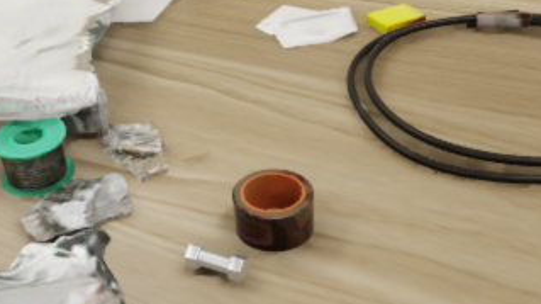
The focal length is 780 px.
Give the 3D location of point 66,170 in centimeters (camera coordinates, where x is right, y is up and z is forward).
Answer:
(-13.1, -1.2, 48.9)

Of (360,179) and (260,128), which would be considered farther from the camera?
(260,128)

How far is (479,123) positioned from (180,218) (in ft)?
0.660

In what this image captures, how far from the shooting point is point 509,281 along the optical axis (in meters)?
0.398

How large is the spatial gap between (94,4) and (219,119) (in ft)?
0.501

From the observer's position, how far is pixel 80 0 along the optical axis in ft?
1.962

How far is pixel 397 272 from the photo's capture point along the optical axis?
405mm

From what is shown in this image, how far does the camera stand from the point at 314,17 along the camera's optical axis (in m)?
0.645

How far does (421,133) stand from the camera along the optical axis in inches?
19.27

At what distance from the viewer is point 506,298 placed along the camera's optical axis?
389mm

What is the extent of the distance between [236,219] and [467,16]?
11.33 inches

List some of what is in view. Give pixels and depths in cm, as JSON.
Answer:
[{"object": "white cloth", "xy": [7, 11], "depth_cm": 55.4}, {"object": "black coiled cord", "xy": [494, 17], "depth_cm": 60.7}]

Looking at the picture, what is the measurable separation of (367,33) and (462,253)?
259 mm

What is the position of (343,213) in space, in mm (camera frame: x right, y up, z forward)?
(39, -34, 446)

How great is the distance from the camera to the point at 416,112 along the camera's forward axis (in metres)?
0.529

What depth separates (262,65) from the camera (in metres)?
0.595
